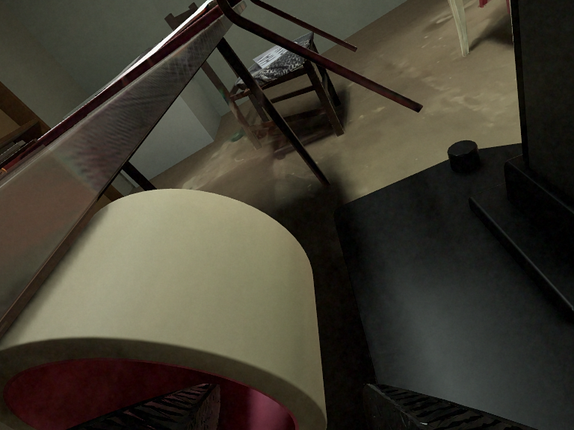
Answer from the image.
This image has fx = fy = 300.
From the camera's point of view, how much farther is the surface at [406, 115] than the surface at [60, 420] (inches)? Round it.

54

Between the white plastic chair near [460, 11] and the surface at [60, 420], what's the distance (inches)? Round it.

76

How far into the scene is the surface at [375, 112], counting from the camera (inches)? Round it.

65

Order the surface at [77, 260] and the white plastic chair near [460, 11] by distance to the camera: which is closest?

surface at [77, 260]

